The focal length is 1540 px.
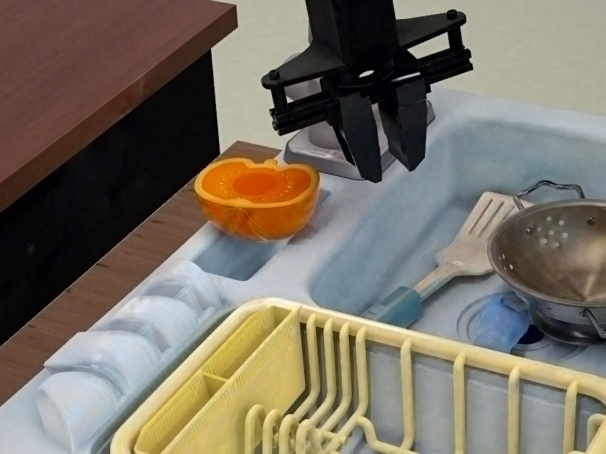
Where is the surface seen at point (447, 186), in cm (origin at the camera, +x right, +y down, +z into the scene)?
(8.3, -2.3, 88.2)

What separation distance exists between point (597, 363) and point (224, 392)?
20.9 cm

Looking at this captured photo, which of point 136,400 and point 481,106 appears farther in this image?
point 481,106

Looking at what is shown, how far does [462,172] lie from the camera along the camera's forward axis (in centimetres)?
88.5

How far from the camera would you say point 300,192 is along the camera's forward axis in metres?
0.749

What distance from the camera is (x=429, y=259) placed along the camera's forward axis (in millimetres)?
849

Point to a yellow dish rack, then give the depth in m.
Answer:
(259, 352), 0.673 m

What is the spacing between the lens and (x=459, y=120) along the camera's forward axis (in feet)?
2.849

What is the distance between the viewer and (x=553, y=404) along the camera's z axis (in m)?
0.653

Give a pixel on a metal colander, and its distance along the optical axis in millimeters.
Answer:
[604, 265], 811 millimeters

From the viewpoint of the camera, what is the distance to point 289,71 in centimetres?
70.8

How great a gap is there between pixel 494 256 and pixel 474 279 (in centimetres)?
5.6

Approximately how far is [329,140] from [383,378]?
0.172 meters

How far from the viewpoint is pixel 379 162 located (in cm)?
73.2

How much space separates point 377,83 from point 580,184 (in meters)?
0.185

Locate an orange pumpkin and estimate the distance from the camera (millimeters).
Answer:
[226,201], 746 millimeters

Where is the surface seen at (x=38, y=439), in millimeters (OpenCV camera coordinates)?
(-110, 89, 638)

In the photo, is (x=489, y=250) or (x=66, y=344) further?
(x=489, y=250)

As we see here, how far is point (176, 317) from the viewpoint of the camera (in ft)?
2.262

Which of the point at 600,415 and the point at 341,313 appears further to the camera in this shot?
the point at 341,313
